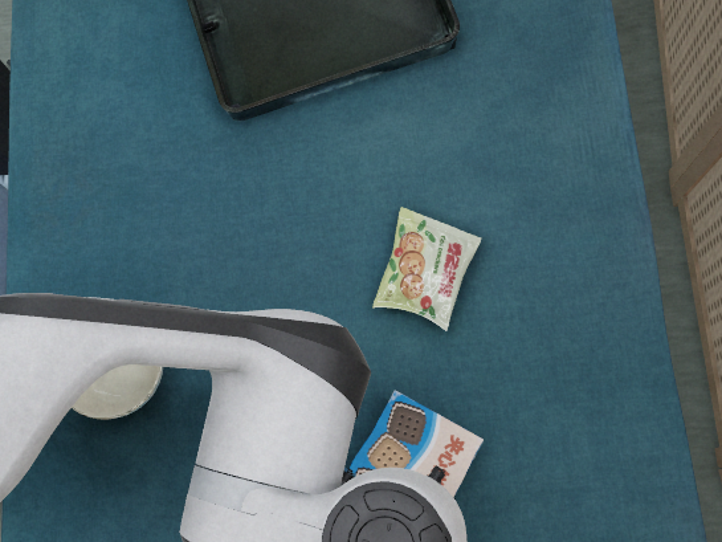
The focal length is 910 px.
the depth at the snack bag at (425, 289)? ~37.9 inches.
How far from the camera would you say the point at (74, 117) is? ~41.9 inches.
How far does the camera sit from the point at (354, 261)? ~39.6 inches.
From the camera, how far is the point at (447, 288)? ~38.0 inches.
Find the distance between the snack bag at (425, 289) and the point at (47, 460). ~17.6 inches.
